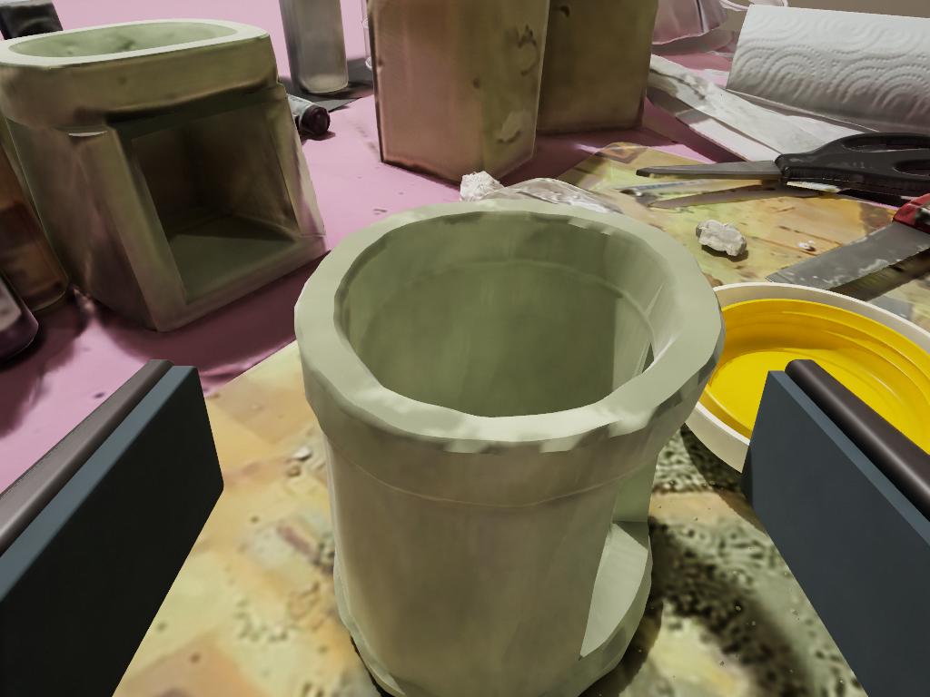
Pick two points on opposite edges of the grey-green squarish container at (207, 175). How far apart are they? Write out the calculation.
Physical span ~ 11.9 cm
Opposite edges: (120, 22), (205, 314)
Span in pixels = sqrt((205 - 120)**2 + (314 - 22)**2) = 304 px
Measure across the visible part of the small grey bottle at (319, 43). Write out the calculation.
Physical span ~ 4.1 cm
Opposite edges: (286, 48), (344, 41)
Span in pixels = sqrt((344 - 286)**2 + (48 - 41)**2) = 58 px
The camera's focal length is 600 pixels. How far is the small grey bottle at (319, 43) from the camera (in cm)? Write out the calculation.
Depth = focal length * physical span / span in pixels = 600 * 4.1 / 58 = 42.4 cm
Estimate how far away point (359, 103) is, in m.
0.42
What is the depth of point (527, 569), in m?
0.09
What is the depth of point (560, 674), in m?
0.11
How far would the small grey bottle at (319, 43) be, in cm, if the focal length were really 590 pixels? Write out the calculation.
Depth = focal length * physical span / span in pixels = 590 * 4.1 / 58 = 41.7 cm
